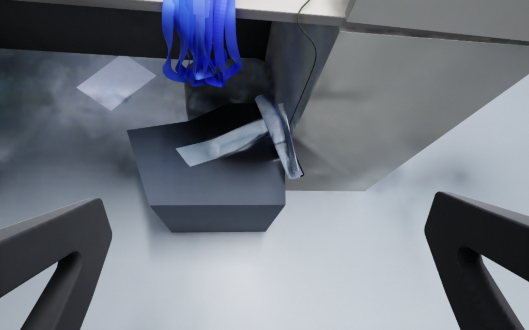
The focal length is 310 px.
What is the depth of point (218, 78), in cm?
49.5
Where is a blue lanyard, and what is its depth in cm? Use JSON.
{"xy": [211, 32], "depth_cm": 40.1}
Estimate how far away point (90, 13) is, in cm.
103.8
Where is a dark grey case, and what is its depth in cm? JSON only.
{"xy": [202, 194], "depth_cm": 70.3}
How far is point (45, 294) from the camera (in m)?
0.072
